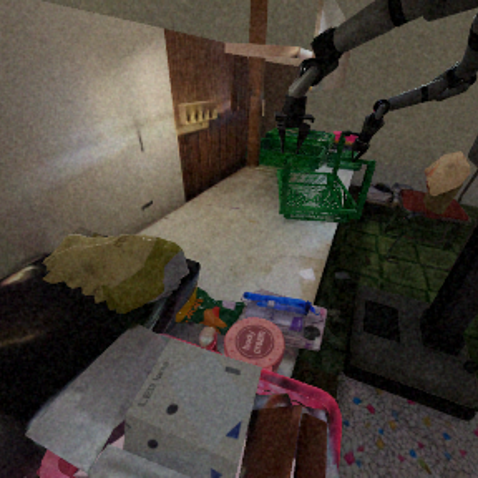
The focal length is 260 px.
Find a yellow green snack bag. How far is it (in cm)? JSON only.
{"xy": [115, 261], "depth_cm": 35.1}
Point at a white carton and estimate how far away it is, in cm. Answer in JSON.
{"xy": [198, 434], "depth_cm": 23.7}
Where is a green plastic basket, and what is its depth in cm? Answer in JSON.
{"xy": [349, 214], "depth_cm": 83.9}
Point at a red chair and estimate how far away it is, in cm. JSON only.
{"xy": [409, 204], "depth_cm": 171.9}
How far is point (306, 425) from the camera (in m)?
0.264
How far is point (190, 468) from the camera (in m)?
0.239
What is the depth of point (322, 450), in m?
0.248
